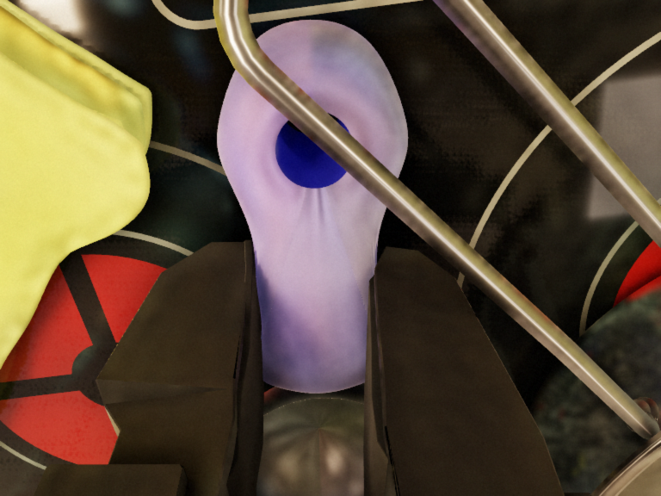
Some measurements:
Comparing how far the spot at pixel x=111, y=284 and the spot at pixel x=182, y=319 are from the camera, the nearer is the spot at pixel x=182, y=319.
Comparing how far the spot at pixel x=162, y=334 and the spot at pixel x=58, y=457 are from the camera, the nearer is the spot at pixel x=162, y=334.
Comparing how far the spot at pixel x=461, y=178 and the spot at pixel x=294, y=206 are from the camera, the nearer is the spot at pixel x=294, y=206.
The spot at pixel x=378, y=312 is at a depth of 7.0 cm.
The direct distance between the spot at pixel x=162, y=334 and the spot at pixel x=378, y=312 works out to 2.6 cm.
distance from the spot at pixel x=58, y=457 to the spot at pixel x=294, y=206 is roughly 8.3 cm
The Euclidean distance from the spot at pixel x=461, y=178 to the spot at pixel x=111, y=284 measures 5.8 cm.
